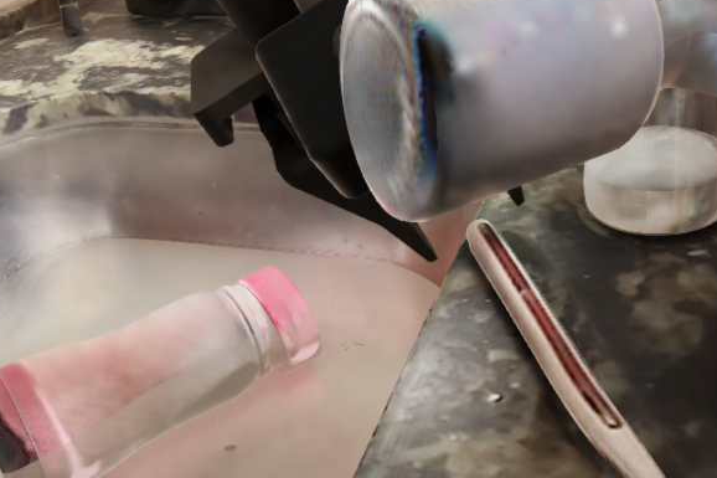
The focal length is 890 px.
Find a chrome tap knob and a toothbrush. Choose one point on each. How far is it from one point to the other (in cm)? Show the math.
Chrome tap knob: pixel (576, 46), depth ≈ 13.2 cm
Toothbrush: pixel (598, 415), depth ≈ 25.2 cm
Difference in the image plane ≈ 9.0 cm
Depth difference = 25.2 − 13.2 = 12.0 cm
Straight-line distance = √(difference in the image plane² + depth difference²) = √(9.0² + 12.0²) = 15.0 cm
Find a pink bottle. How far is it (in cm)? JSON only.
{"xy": [27, 401], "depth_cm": 40.6}
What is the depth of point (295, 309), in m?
0.480
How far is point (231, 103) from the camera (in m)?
0.256
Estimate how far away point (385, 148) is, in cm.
13.6
